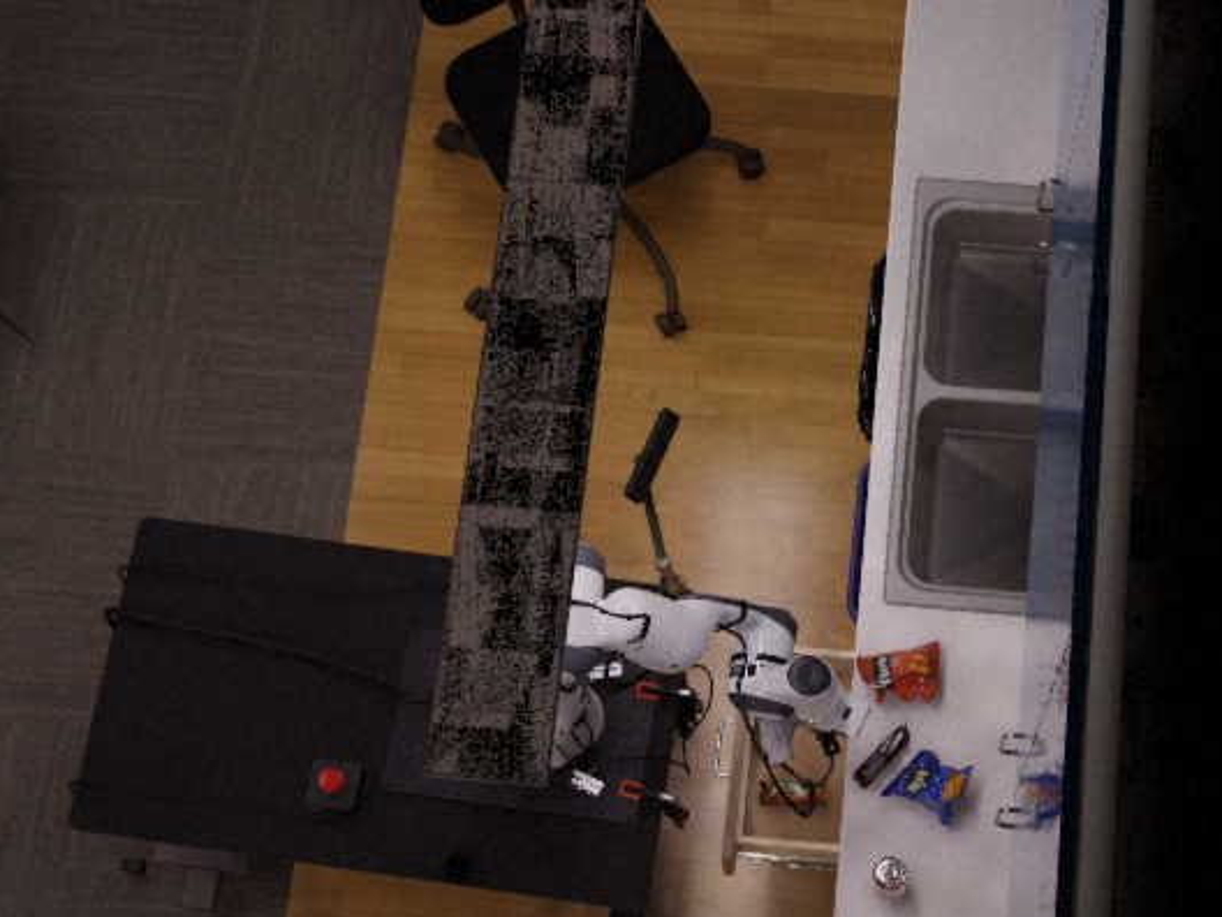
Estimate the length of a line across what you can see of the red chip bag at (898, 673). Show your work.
Real size ~ 13.1 cm
Opposite edges: (861, 675), (937, 672)
Size in the image = sqrt((937 - 861)**2 + (675 - 672)**2) = 76 px
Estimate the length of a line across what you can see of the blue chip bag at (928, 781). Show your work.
Real size ~ 11.0 cm
Opposite edges: (902, 769), (959, 796)
Size in the image = sqrt((959 - 902)**2 + (796 - 769)**2) = 63 px
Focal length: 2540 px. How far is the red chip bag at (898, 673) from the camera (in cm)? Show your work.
Depth = focal length * real size / size in the image = 2540 * 13.1 / 76 = 437.8 cm
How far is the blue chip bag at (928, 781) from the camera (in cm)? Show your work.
Depth = focal length * real size / size in the image = 2540 * 11.0 / 63 = 443.5 cm
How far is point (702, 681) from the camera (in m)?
5.338
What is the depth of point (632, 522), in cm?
545.8
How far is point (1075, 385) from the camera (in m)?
3.267
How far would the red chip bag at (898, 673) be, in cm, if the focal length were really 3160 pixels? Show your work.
Depth = focal length * real size / size in the image = 3160 * 13.1 / 76 = 544.7 cm
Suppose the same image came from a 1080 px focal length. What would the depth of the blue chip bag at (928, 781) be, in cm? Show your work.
Depth = focal length * real size / size in the image = 1080 * 11.0 / 63 = 188.6 cm
